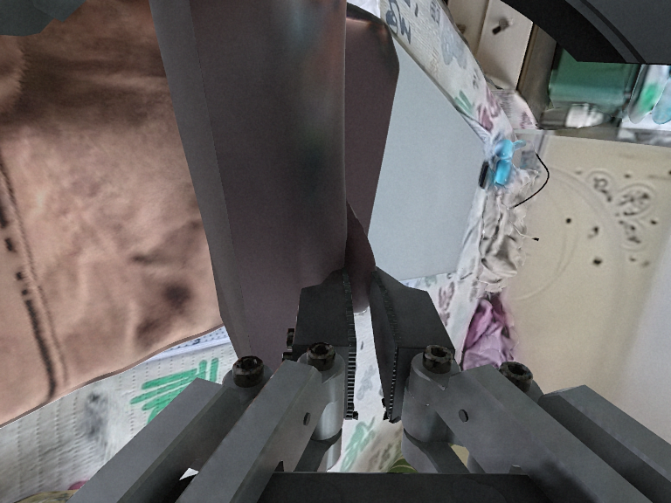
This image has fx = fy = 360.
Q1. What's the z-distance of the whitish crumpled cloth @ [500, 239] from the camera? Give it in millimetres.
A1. Around 1334 mm.

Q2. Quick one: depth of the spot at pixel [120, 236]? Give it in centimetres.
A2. 22.6 cm or so.

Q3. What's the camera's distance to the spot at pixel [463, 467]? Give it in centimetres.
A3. I'd say 6.7 cm.

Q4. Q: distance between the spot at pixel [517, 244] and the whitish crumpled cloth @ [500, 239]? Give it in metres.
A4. ~0.130 m

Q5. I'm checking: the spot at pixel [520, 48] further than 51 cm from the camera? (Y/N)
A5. Y

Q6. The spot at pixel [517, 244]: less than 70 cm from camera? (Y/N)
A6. N

